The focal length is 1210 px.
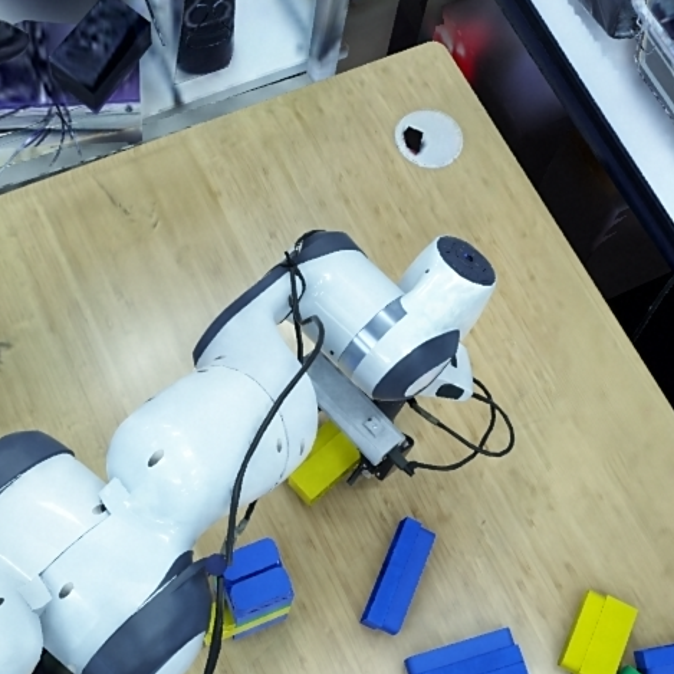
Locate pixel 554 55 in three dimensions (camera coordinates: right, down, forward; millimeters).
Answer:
(304, -395, 1676)

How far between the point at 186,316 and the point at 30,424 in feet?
0.737

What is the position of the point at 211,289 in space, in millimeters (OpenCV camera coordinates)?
(-156, -59, 1509)

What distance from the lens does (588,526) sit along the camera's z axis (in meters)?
1.437

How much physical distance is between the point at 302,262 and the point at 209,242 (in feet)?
1.436

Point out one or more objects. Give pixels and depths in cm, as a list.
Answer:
- yellow building block [612,622]: 136.2 cm
- grommet cap [434,130]: 163.1 cm

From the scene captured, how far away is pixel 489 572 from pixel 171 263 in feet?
1.774

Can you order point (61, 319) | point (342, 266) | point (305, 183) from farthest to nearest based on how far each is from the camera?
point (305, 183), point (61, 319), point (342, 266)

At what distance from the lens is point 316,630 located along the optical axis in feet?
4.458

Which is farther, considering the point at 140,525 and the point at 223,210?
the point at 223,210

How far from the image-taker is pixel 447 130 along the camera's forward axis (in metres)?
1.634

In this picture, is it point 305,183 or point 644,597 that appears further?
point 305,183

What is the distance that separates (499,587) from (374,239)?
46.6 cm

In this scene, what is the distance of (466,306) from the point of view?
3.785ft

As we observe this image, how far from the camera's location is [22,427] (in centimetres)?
141.6

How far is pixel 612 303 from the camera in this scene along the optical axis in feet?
8.009

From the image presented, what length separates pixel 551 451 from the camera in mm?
1469

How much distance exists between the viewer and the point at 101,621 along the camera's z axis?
82.6 centimetres
